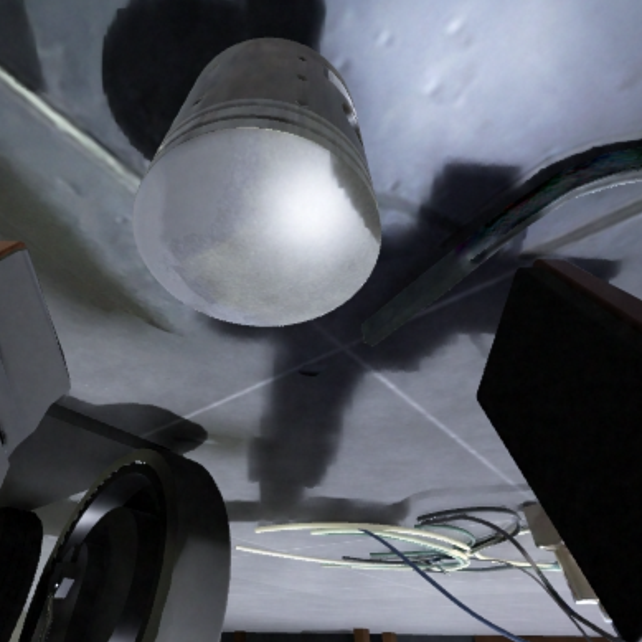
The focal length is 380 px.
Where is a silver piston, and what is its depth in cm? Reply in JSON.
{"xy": [254, 210], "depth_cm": 7.6}
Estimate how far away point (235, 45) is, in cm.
11.1
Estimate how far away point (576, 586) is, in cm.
35.1
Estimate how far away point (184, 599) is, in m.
0.212
